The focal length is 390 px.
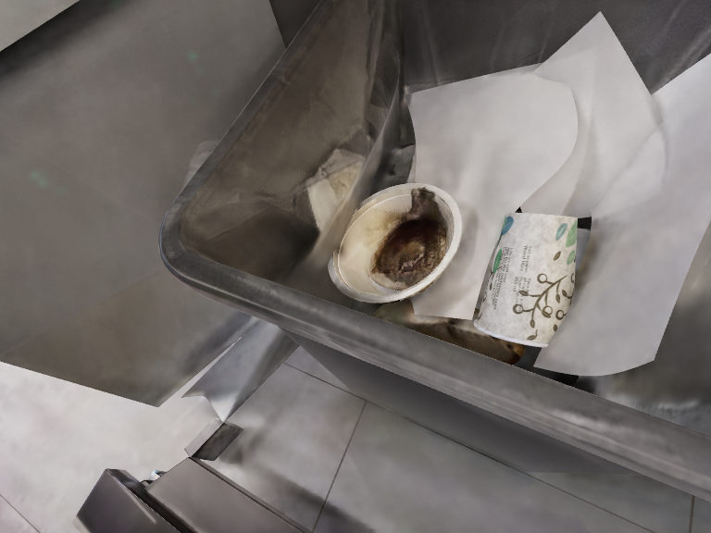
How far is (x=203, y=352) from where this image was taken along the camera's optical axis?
0.659 metres

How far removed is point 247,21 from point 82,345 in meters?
0.433

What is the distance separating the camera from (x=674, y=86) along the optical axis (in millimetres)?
353

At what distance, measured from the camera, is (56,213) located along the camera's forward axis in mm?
363

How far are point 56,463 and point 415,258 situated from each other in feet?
2.762

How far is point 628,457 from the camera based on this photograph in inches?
6.94

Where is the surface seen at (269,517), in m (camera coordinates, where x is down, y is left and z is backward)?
(0.337, 0.116, -0.518)

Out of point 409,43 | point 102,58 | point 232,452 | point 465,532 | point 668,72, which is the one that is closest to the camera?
point 102,58

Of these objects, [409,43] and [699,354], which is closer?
[699,354]

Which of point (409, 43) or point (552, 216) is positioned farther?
point (409, 43)

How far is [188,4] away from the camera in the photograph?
1.102ft

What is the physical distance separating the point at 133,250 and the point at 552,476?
665 mm

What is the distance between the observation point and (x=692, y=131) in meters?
0.323

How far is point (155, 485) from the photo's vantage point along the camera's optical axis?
56.3 cm

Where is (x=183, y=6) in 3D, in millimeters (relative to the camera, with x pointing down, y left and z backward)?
(-229, 152, -335)

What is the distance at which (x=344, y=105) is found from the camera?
0.377 metres

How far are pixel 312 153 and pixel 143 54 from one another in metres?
0.173
